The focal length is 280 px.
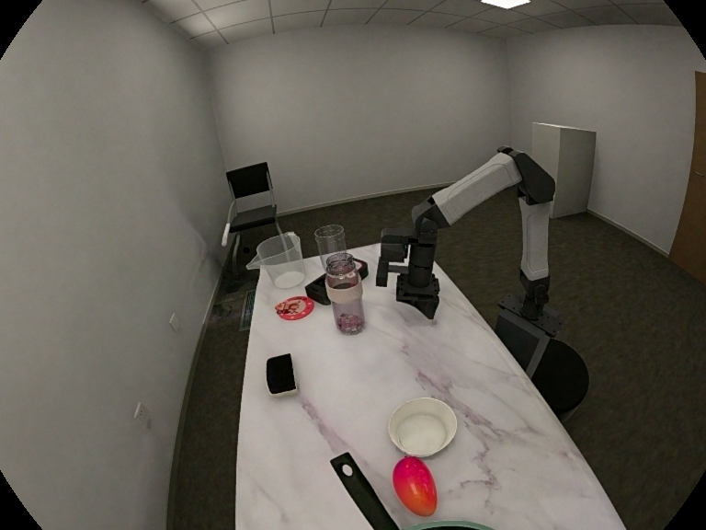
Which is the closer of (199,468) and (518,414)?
(518,414)

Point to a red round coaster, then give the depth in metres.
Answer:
(290, 305), 0.849 metres

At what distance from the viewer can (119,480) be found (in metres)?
0.561

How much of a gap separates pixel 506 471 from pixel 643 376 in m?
1.555

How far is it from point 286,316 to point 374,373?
331 millimetres

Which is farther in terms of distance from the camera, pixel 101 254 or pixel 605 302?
pixel 605 302

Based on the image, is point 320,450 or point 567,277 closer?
point 320,450

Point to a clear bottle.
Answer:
(340, 267)

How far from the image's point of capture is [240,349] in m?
1.678

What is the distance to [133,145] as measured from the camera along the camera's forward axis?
1.193 metres

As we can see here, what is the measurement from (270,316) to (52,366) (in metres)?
0.810

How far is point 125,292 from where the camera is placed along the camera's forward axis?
1.027 meters

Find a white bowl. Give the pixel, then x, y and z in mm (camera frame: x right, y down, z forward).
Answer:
(425, 435), at (134, 317, 445)

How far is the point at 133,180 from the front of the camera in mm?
1201

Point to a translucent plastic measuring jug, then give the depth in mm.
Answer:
(286, 253), 859 mm

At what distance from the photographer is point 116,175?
3.376ft

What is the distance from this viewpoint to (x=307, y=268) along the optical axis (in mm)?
1038

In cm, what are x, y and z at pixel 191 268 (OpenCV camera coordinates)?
(-121.4, 2.4, 187.8)

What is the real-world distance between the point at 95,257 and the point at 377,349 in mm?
1190

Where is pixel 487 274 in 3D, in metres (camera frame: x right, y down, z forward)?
(1.056, 0.076, 2.032)

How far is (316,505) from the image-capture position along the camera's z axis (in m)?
0.349
